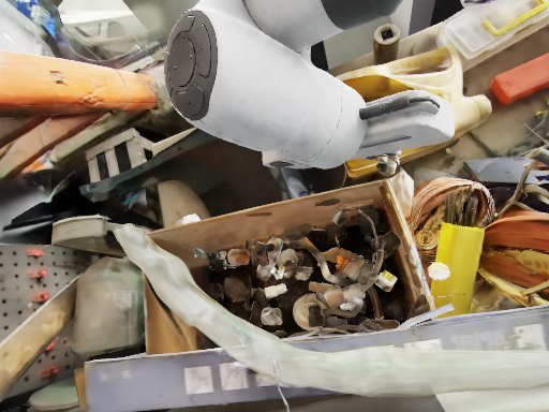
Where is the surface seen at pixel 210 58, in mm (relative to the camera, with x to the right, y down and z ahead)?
(-41, -95, 213)

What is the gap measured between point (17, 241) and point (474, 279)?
154.2cm

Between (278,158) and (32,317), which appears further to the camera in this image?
(32,317)

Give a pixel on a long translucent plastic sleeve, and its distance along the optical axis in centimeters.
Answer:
[368,371], 36.6 centimeters

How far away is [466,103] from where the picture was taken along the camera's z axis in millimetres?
628

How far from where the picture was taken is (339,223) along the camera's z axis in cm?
58.3

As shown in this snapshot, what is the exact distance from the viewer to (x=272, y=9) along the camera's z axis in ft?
0.792

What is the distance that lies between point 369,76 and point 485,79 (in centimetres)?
25.5

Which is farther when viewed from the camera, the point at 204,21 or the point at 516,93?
the point at 516,93

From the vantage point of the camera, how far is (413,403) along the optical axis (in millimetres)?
503

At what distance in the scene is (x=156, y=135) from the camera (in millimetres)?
1426

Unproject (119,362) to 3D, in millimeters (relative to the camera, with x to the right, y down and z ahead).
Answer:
(-214, 215, 453)

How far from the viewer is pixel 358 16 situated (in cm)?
22.9

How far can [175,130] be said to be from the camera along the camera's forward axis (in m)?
1.424

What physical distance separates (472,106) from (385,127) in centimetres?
43.3

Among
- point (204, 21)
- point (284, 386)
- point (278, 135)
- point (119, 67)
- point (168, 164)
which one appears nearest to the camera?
point (204, 21)

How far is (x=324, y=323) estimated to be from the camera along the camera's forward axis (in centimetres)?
49.9

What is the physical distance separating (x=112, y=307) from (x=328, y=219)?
0.494m
